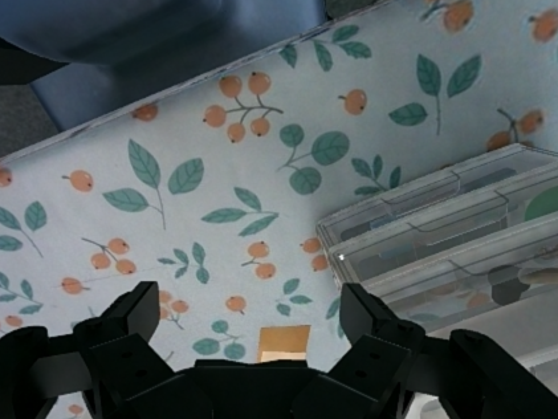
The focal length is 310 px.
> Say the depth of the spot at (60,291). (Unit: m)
0.346 m.
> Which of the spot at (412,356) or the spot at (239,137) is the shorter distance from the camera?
The spot at (412,356).
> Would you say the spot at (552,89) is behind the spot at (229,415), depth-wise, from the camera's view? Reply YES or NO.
YES.
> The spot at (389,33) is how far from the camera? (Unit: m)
0.287 m.
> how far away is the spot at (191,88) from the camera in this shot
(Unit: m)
0.284 m.
